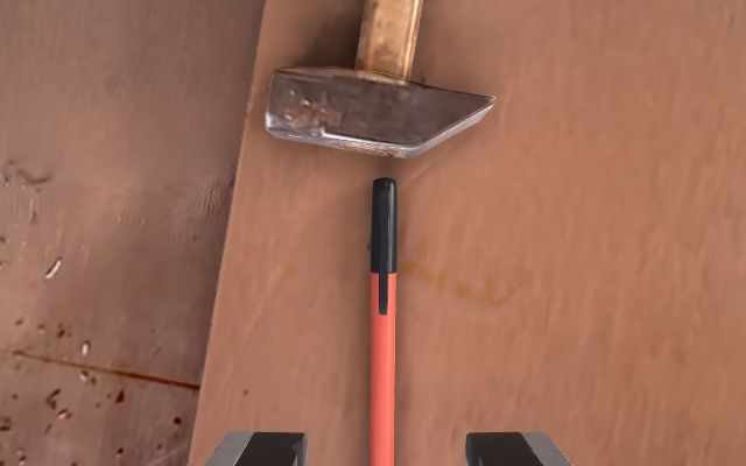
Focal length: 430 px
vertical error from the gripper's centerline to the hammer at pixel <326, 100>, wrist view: Up by 9 centimeters
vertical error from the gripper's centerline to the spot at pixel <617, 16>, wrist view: Up by 13 centimeters
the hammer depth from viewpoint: 15 centimeters
